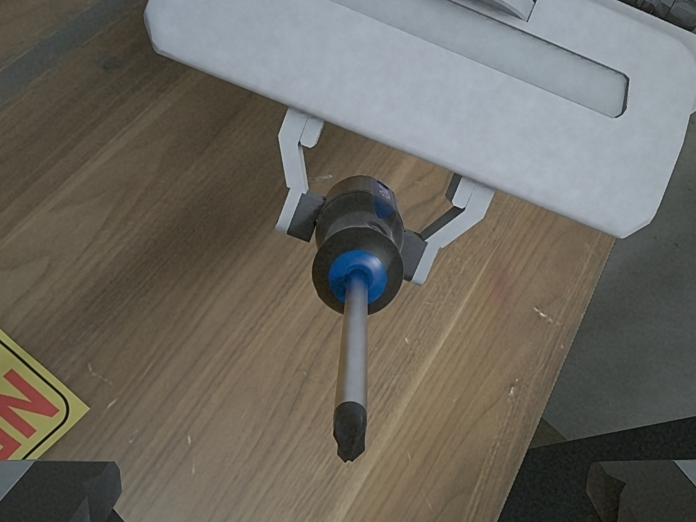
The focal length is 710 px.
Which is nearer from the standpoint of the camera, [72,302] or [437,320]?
[72,302]

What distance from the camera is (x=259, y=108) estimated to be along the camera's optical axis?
1.860 feet

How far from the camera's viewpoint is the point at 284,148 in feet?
0.865

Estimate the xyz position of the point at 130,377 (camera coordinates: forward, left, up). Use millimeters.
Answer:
(447, 137, -74)

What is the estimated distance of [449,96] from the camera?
0.251m

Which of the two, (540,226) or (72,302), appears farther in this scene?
(540,226)

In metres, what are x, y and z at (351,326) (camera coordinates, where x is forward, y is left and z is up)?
(0.161, -0.001, -0.015)

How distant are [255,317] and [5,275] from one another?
0.531 feet

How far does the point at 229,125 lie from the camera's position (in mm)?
548

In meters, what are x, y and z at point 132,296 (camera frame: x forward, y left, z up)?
(0.466, 0.142, -0.023)

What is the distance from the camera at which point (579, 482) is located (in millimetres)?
870

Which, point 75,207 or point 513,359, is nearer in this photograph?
point 75,207

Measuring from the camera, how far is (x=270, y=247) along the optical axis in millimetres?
527

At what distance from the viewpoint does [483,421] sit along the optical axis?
56.1cm

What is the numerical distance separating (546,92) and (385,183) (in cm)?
35.2

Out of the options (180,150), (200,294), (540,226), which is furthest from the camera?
(540,226)

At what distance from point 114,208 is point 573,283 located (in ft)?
1.373

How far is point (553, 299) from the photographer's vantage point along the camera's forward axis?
2.117 feet

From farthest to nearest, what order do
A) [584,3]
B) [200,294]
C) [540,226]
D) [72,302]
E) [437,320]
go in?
[540,226]
[437,320]
[200,294]
[72,302]
[584,3]

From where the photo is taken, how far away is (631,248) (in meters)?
1.235

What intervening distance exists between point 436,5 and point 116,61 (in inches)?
13.60

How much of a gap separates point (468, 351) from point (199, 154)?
0.266 m
